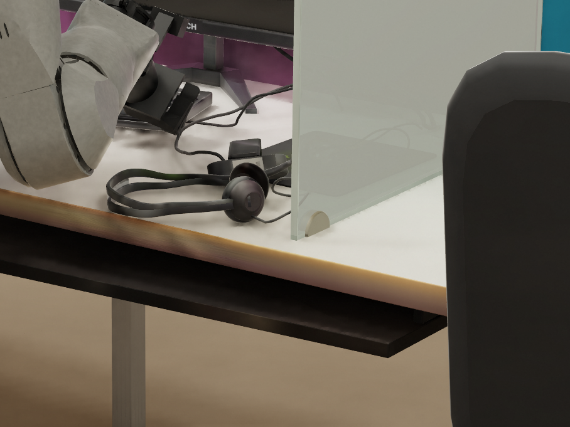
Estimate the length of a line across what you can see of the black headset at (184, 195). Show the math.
Real span ≈ 17.9 cm
Opposite edges: (107, 201), (268, 190)
Span in pixels = √((268 − 107)² + (201 − 190)²) = 161 px
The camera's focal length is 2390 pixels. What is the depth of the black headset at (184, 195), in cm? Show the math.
Depth = focal length × real span / span in pixels = 2390 × 17.9 / 161 = 265.7 cm
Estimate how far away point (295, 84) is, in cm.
248.4
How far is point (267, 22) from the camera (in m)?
3.038
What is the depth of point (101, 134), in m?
2.295
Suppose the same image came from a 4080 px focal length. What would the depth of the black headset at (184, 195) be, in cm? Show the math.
Depth = focal length × real span / span in pixels = 4080 × 17.9 / 161 = 453.6 cm
